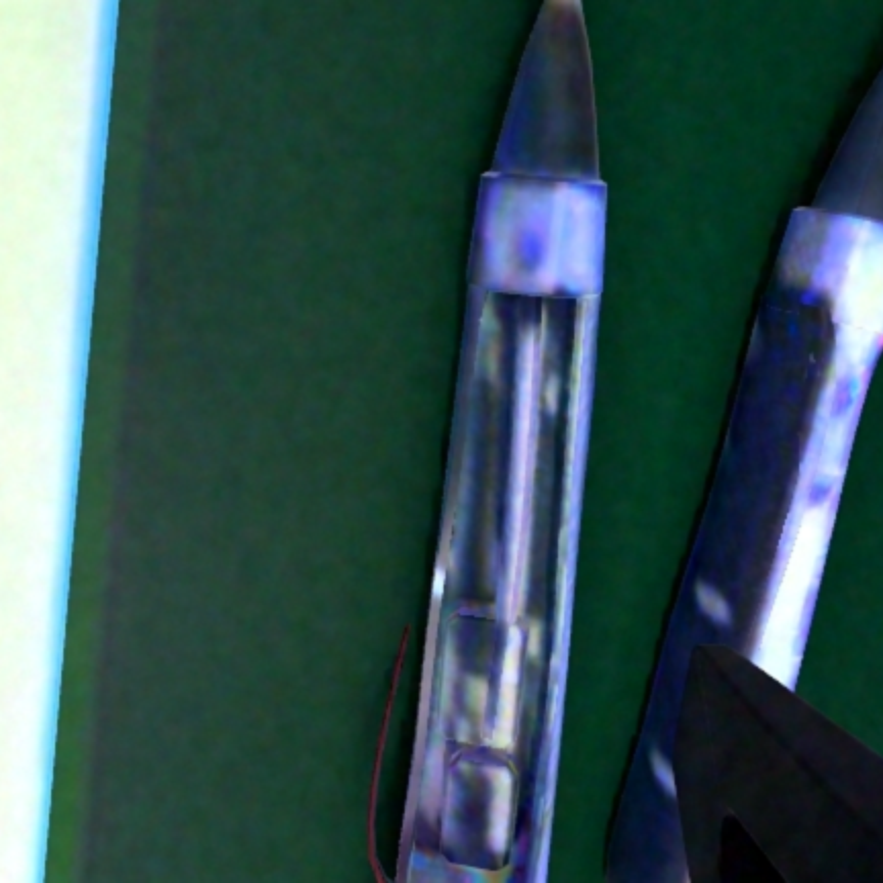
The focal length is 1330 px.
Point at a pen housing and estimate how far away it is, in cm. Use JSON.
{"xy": [520, 428], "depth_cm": 22.2}
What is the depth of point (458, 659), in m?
0.232
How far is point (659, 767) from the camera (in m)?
0.245
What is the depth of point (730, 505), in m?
0.237
